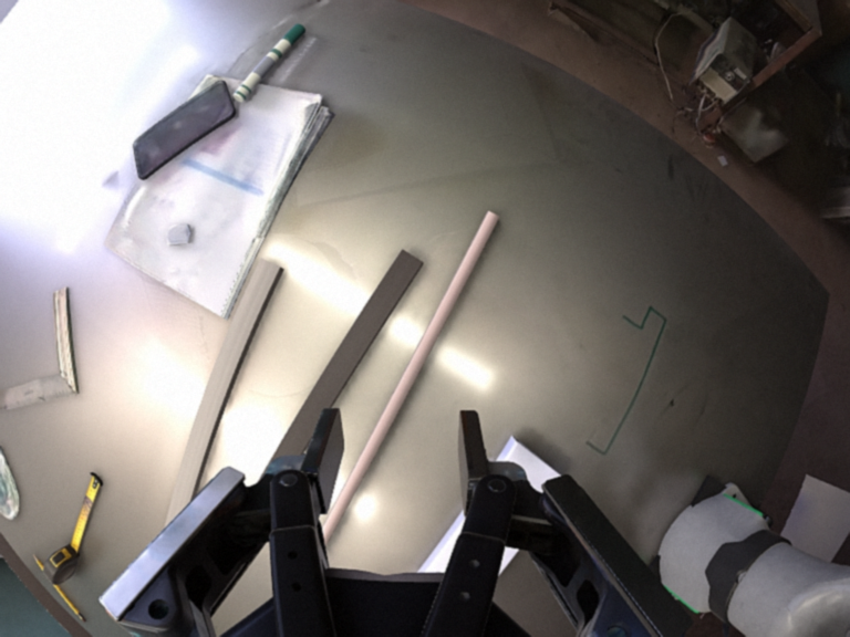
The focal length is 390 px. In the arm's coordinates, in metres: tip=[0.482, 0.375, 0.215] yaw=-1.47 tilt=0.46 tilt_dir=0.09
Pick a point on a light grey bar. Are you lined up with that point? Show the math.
Light grey bar: pixel (248, 305)
Where the gripper would land: (413, 377)
Offset right in the picture ≈ -0.179 m
Offset up in the picture ≈ 0.071 m
Picture right, in the arm's axes = (cos(yaw), sin(yaw)) = (cos(-1.47), sin(-1.47)) = (0.101, -0.995)
Picture up, in the arm's axes = (-sin(yaw), cos(yaw)) = (0.995, 0.101)
Move = offset right · picture right + offset up · picture up = -0.179 · (0.101, -0.995) + 0.071 · (0.995, 0.101) = (0.053, 0.185) m
New position = tip + move = (0.482, 0.375) + (0.053, 0.185) = (0.535, 0.560) m
Length of the move = √(0.053² + 0.185²) = 0.192 m
Lined up (within 0.02 m)? 0.192 ≥ 0.02, so no
